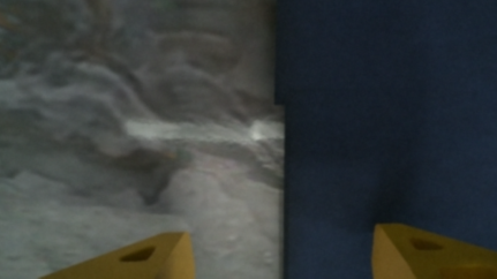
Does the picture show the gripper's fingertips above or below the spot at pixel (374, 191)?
below
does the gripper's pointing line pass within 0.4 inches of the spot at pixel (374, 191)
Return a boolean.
false
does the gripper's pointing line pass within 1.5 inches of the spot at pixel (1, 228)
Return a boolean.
false
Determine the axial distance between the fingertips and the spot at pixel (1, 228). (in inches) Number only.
0.4
